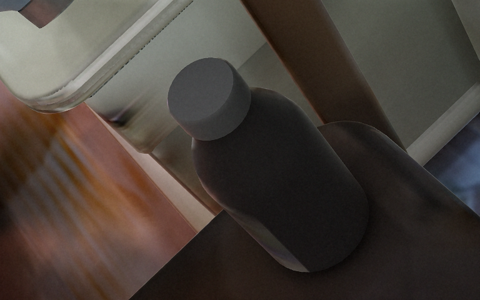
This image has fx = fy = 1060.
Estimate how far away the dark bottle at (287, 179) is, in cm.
52.6
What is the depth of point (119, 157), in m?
1.264
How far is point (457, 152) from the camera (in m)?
1.070
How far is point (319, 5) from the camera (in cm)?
57.5
